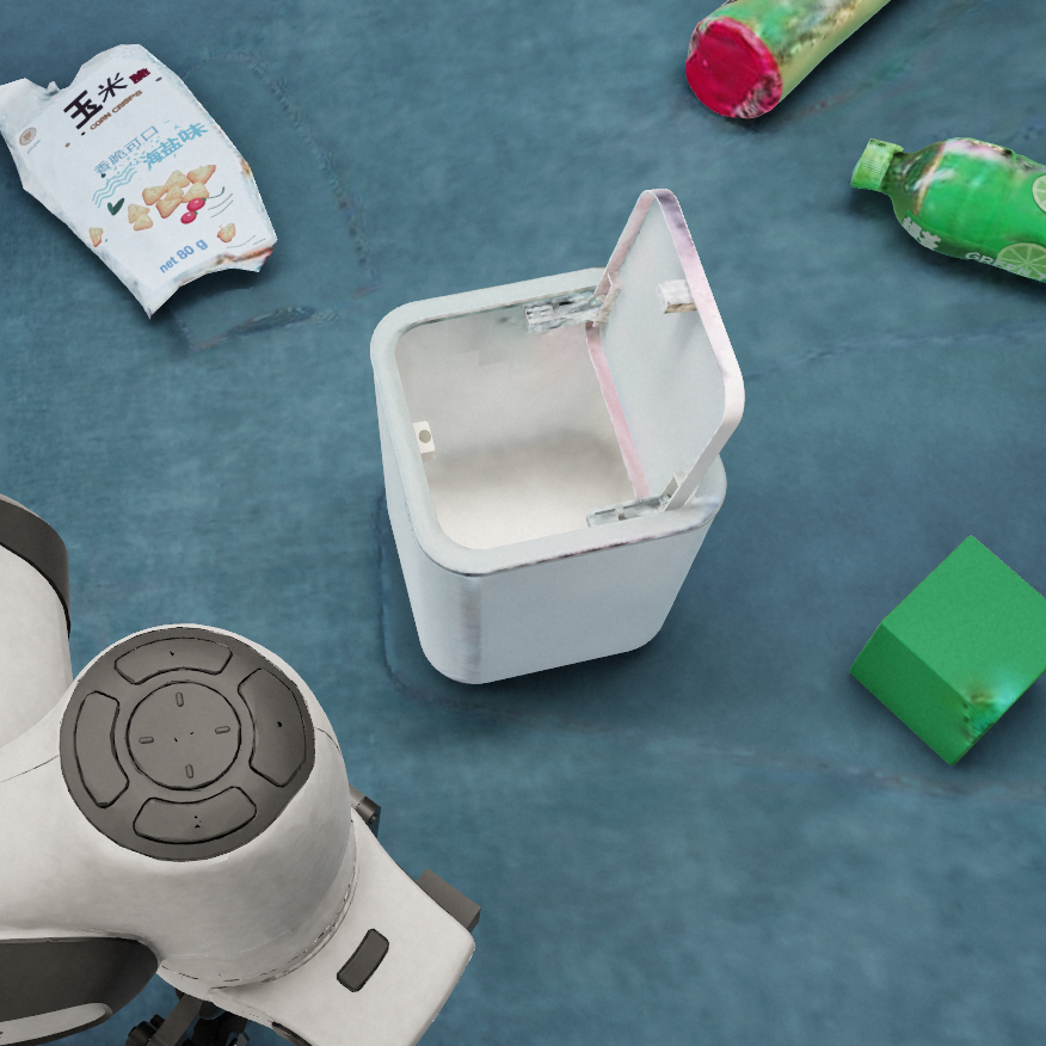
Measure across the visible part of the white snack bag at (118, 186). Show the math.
Real size: about 10.9 cm
Edge pixels: (69, 227), (208, 114)
Size in the image = sqrt((208 - 69)^2 + (227 - 114)^2) = 179 px
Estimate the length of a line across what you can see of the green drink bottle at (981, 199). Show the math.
Real size: about 6.7 cm
Edge pixels: (965, 258), (997, 145)
Size in the image = sqrt((997 - 965)^2 + (258 - 145)^2) = 117 px
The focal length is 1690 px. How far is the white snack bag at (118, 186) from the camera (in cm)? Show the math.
Distance from the camera = focal length * real size / size in the image = 1690 * 10.9 / 179 = 102.9 cm
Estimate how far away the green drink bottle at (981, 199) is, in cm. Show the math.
Distance from the camera = focal length * real size / size in the image = 1690 * 6.7 / 117 = 96.8 cm
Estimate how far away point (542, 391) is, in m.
0.888
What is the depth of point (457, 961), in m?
0.597
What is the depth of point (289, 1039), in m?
0.596
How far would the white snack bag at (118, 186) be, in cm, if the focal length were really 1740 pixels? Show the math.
Distance from the camera = focal length * real size / size in the image = 1740 * 10.9 / 179 = 106.0 cm
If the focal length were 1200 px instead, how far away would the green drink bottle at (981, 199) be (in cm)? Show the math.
Distance from the camera = focal length * real size / size in the image = 1200 * 6.7 / 117 = 68.7 cm
